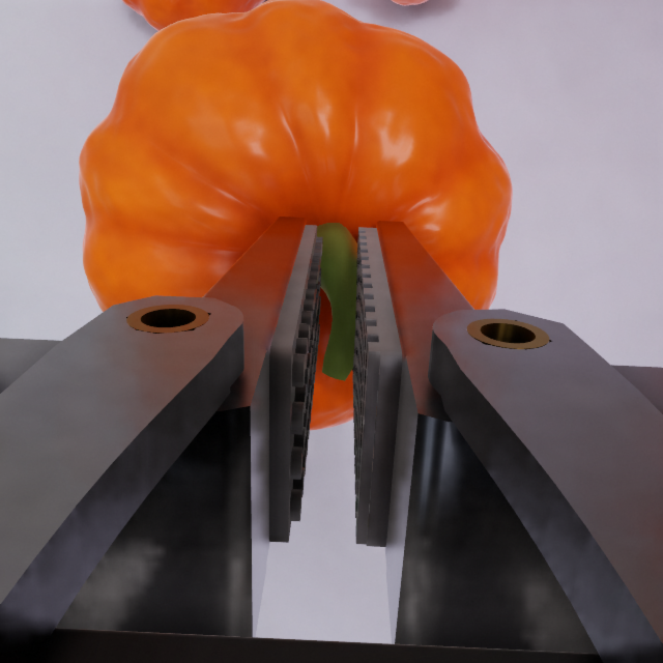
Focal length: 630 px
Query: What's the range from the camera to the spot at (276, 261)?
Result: 8.0 centimeters.
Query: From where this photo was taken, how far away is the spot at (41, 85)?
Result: 33.1 centimeters.
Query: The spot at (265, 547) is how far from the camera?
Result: 6.1 centimeters.
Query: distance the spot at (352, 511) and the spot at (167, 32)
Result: 29.0 centimeters.
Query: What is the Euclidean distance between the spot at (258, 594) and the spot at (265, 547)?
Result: 0.5 centimeters.
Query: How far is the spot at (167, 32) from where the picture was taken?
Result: 10.9 centimeters.
